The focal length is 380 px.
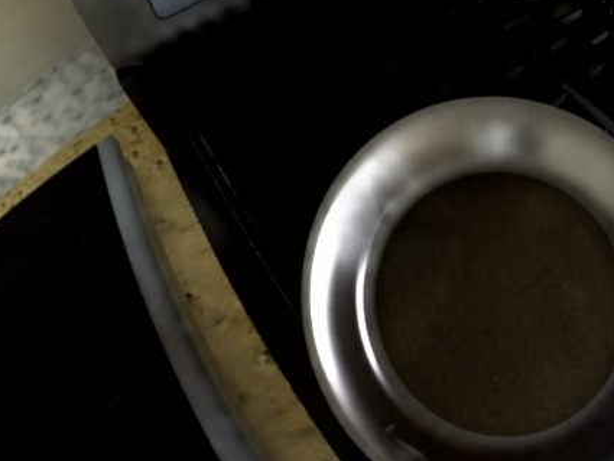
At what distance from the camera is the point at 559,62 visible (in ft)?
1.196

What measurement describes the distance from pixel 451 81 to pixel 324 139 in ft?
0.445

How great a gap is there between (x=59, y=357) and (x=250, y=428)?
15.5 cm

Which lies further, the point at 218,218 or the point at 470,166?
the point at 218,218

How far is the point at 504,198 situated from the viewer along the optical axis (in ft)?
0.834

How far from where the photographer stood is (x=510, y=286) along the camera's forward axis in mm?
227

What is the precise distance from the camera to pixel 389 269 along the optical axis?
0.815 feet

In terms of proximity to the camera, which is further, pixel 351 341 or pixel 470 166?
pixel 470 166

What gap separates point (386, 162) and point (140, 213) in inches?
7.85

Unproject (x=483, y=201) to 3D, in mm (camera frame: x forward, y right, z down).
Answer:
(256, 128, -20)

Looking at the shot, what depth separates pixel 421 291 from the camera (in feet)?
0.781

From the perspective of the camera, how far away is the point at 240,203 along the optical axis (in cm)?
29.4

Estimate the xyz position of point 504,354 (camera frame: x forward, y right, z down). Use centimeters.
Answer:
(21.0, 12.4, 8.1)

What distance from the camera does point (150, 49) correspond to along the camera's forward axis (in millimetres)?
273

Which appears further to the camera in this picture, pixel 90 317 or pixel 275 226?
pixel 275 226

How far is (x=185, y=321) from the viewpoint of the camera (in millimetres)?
250

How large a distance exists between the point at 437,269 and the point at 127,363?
0.219 meters
